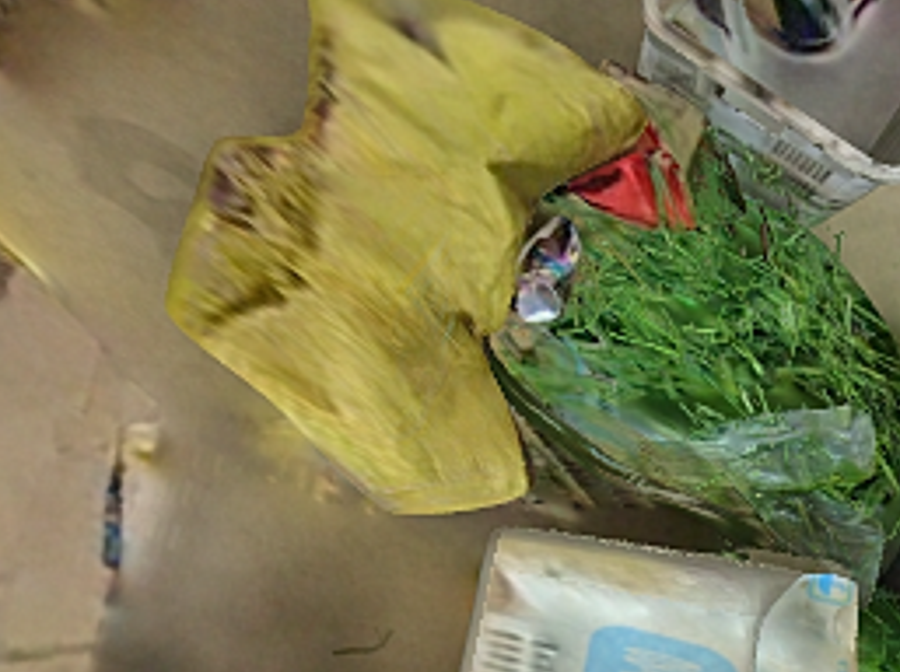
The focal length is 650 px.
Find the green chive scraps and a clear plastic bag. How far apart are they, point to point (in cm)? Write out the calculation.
Green chive scraps: pixel (719, 344), depth: about 84.9 cm
Clear plastic bag: pixel (817, 425), depth: about 76.8 cm
Offset in the image plane: about 13.2 cm
Depth offset = 84.9 - 76.8 = 8.1 cm
Total distance = sqrt(offset in the image plane^2 + depth offset^2) = sqrt(13.2^2 + 8.1^2) = 15.5 cm
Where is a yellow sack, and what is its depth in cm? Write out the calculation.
Location: (404, 176)
Opposite edges: (326, 458), (472, 3)
Span in pixels = sqrt((472 - 326)^2 + (458 - 3)^2) = 478 px
Real span: about 67.4 cm
Distance from the camera = focal length * real span / span in pixels = 650 * 67.4 / 478 = 91.7 cm
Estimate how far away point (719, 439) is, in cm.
77.6
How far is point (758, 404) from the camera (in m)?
0.784
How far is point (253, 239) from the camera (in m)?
0.880
